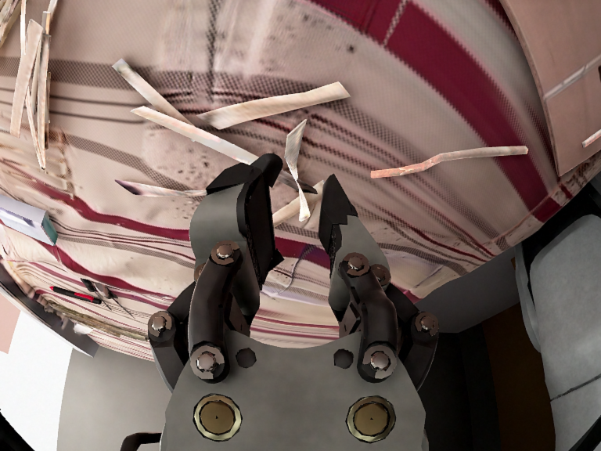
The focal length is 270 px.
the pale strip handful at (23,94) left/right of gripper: left
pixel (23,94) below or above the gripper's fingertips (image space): above
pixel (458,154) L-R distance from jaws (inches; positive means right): 4
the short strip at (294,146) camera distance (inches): 6
